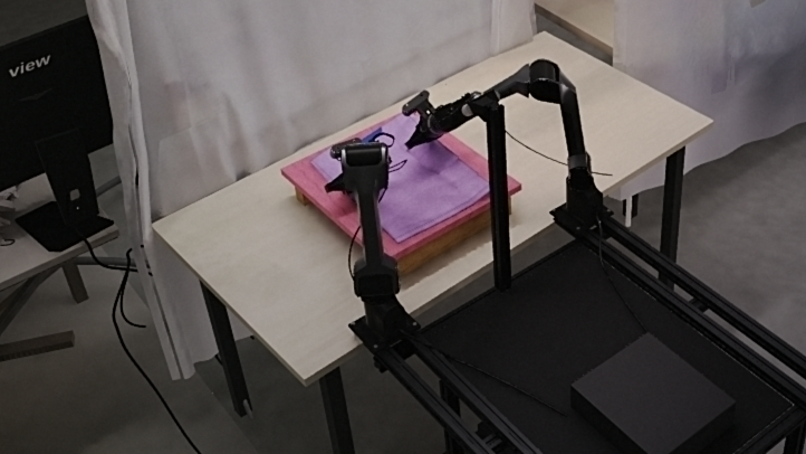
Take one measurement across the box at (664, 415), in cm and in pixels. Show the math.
True size ≈ 27.3 cm
Edge pixels: (599, 363), (704, 447)
Size in pixels = sqrt((704 - 599)^2 + (447 - 363)^2) = 134 px
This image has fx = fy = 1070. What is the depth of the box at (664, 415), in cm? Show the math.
Depth = focal length * true size / size in pixels = 1070 * 27.3 / 134 = 218.0 cm
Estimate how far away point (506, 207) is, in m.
2.410
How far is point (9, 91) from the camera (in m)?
2.500
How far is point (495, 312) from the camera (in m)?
2.488
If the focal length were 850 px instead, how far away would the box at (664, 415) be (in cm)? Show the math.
Depth = focal length * true size / size in pixels = 850 * 27.3 / 134 = 173.2 cm
